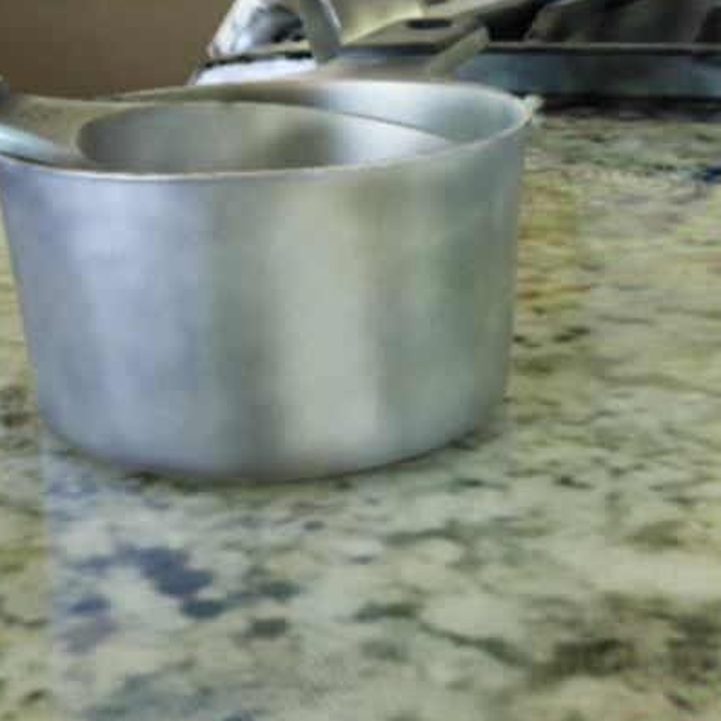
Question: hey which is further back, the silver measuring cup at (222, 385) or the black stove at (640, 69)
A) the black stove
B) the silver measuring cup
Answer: A

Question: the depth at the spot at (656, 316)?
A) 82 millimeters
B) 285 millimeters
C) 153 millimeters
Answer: B

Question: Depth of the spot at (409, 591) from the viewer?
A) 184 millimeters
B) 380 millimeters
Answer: A

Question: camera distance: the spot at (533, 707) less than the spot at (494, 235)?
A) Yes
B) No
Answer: A

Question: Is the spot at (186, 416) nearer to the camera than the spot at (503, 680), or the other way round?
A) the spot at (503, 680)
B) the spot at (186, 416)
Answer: A

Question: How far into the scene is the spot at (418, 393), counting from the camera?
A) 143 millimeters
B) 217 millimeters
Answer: B

